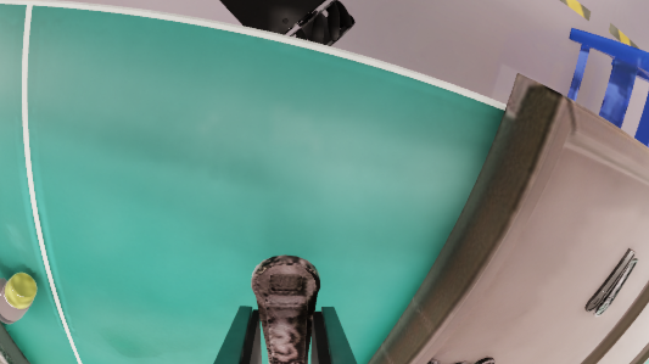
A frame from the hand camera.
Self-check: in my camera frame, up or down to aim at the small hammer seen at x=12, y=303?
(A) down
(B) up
(A) down

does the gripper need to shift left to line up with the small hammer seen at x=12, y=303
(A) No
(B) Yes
(B) Yes

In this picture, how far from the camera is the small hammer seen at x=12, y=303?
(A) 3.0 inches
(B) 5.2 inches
(B) 5.2 inches

